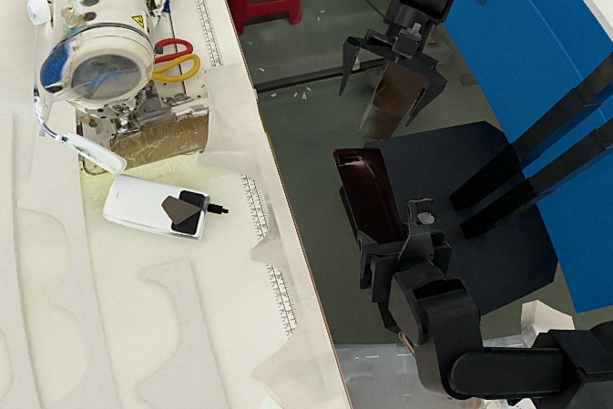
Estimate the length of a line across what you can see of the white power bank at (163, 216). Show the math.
True span ~ 7.0 cm
Edge pixels: (160, 234), (171, 185)
Span in pixels = sqrt((171 - 160)**2 + (234 - 185)**2) = 50 px
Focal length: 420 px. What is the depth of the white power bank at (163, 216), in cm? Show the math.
Distance = focal length * true span / span in pixels = 420 * 7.0 / 50 = 58.8 cm
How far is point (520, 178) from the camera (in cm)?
129.1
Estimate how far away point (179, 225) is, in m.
0.560
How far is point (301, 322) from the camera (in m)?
0.559
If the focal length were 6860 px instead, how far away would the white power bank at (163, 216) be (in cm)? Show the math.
Distance = focal length * true span / span in pixels = 6860 * 7.0 / 50 = 960.4 cm
